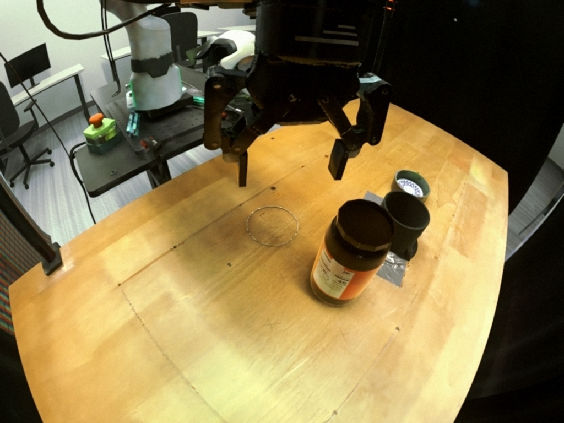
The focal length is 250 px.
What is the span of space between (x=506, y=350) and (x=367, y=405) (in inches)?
22.17

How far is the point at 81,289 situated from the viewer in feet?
0.894

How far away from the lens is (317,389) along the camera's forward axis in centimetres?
22.8

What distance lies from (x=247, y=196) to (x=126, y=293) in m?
0.248

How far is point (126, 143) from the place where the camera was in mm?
553

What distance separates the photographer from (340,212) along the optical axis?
0.767 ft

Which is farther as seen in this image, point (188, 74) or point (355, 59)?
point (188, 74)

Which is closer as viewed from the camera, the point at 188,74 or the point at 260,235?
the point at 260,235

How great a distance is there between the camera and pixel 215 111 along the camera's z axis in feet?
0.519

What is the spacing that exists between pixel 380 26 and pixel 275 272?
942 millimetres

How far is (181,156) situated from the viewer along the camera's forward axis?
192.2 cm

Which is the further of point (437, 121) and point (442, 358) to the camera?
point (437, 121)

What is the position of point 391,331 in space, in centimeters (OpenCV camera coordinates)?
(14.1, 15.5, 27.7)

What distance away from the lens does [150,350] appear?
0.238 m

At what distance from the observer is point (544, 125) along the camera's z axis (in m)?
0.477

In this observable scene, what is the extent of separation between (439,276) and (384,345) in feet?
0.507

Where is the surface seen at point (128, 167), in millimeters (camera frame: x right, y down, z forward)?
(-345, -98, 485)
